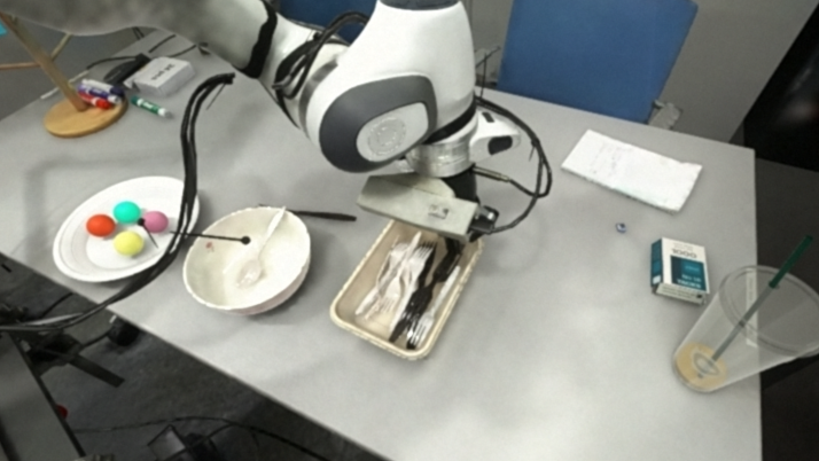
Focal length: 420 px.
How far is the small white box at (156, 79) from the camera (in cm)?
99.6
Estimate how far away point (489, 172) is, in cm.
47.7
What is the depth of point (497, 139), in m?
0.458
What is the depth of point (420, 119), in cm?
37.1
